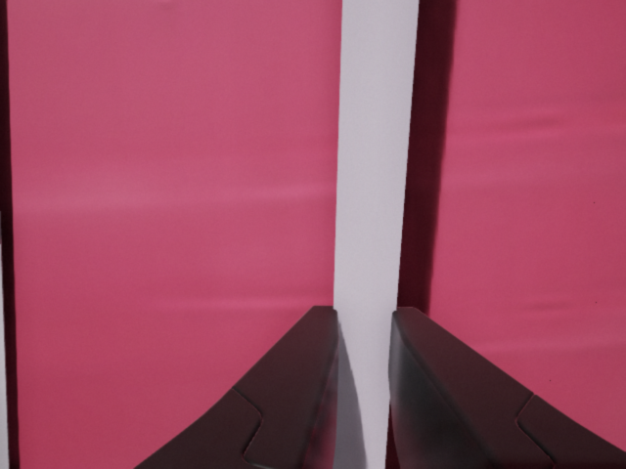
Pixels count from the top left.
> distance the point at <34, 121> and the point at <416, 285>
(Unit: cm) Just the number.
8.3
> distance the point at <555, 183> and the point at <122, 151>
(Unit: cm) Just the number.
8.5
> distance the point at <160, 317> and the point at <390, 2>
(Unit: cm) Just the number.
8.7
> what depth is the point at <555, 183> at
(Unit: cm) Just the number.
12.9
